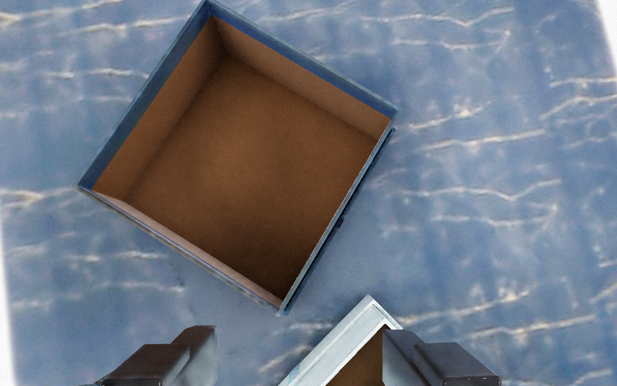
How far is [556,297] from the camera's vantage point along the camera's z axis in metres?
0.338

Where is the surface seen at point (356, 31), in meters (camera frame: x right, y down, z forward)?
(0.039, -0.131, 0.361)

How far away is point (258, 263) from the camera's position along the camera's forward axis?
12.66 inches

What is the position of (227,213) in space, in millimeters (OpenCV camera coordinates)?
(-60, 15, 327)

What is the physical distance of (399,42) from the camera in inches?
14.20

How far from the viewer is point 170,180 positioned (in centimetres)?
33.1

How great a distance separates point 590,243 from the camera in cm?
34.4

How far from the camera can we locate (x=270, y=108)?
34.0 centimetres

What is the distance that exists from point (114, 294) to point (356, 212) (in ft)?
0.630

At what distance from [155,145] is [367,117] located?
0.511ft

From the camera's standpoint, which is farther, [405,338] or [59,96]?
[59,96]

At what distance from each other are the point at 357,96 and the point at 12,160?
268 mm

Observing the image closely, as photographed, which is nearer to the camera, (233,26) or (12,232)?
(233,26)

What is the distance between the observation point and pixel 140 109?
0.915ft

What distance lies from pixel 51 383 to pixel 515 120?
1.329 feet

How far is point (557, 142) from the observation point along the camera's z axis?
1.159 ft

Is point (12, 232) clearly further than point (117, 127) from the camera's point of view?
Yes

